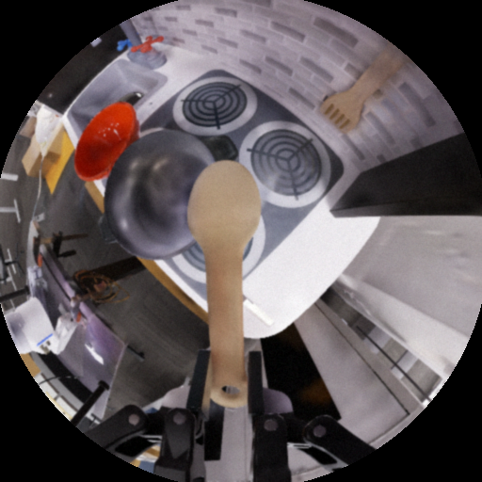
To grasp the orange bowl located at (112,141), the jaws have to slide left.
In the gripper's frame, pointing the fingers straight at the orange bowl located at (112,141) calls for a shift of 184 mm to the left and 186 mm up.
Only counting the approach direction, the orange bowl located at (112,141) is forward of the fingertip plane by 143 mm.
